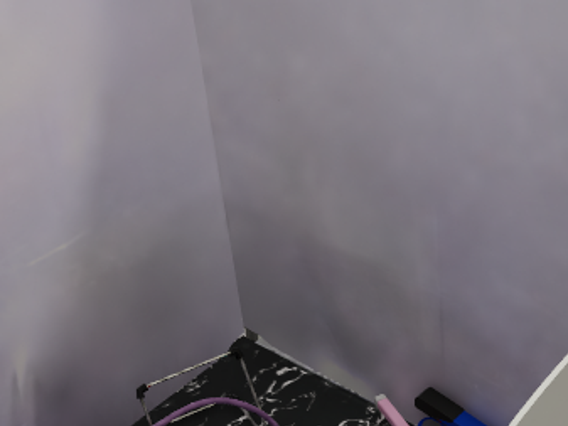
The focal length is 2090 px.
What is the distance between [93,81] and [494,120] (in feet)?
1.86

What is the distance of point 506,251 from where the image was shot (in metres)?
2.61

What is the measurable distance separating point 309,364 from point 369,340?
0.17 meters

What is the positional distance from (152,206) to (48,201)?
188mm

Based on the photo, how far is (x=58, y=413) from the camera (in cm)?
292.4

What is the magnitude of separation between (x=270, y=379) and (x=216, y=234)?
223mm

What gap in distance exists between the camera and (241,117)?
2866 millimetres

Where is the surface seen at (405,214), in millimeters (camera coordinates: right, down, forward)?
(158, 2, 2714)

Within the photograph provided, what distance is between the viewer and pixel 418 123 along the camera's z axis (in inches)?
102.41

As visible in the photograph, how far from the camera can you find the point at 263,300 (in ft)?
10.06

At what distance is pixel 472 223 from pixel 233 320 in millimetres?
607

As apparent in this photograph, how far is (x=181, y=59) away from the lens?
284.4 centimetres

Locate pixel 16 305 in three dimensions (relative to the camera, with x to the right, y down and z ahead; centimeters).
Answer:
(-35.7, 12.4, 280.0)

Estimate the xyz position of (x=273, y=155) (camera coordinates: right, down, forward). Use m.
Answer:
(-0.014, -0.078, 2.858)

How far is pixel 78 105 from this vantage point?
9.031 feet

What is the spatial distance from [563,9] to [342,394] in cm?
84.0

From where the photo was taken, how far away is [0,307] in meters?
2.78

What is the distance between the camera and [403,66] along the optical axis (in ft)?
8.42
